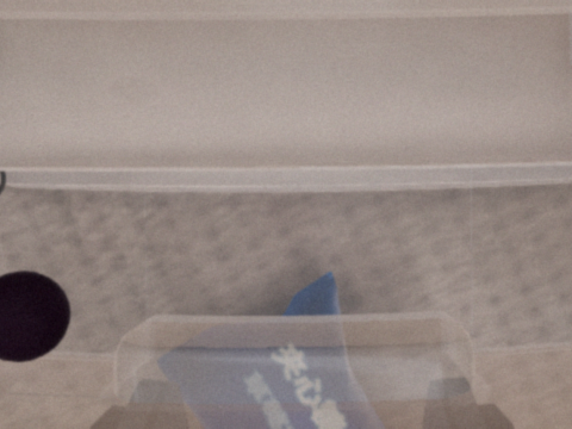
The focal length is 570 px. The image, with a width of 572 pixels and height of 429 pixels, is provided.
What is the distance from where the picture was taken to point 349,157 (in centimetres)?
6.5

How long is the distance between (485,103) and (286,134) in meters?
0.023

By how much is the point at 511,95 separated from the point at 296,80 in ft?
0.082

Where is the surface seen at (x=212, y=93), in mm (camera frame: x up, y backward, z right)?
(14, -66, -8)

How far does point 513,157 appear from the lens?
64 millimetres

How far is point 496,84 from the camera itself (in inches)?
2.51

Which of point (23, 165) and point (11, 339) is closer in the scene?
point (23, 165)

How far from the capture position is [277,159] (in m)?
0.065

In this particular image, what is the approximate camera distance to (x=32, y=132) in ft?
0.219

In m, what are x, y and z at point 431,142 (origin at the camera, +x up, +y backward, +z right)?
(0.008, -0.064, 0.017)

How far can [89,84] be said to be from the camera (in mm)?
66

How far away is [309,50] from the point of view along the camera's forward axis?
6.5 cm

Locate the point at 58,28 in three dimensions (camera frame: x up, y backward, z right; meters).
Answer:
(0.021, -0.066, -0.026)

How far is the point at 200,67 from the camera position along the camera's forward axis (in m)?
0.066

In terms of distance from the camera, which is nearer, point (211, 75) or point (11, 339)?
point (211, 75)

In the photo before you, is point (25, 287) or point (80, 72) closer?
point (80, 72)

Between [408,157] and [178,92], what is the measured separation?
2.7cm

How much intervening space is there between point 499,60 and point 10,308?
0.098m

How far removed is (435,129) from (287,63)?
0.061 feet

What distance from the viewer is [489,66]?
6.4 cm
